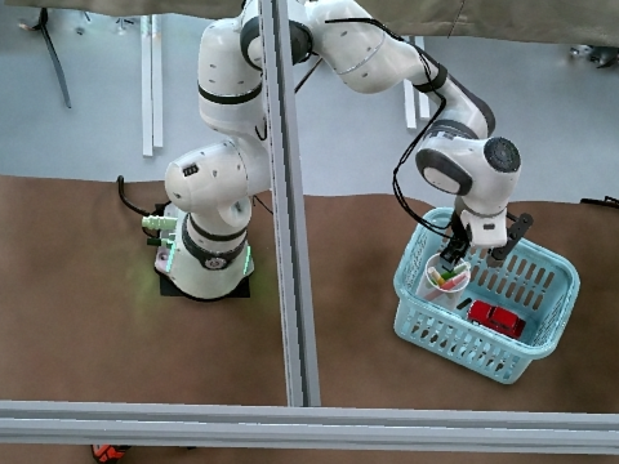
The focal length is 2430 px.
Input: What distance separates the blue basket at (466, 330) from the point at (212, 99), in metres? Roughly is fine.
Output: 0.7
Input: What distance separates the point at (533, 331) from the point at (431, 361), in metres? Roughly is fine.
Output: 0.2
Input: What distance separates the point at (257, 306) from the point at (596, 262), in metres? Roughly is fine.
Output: 0.7
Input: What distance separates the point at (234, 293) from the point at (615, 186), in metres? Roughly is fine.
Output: 1.5
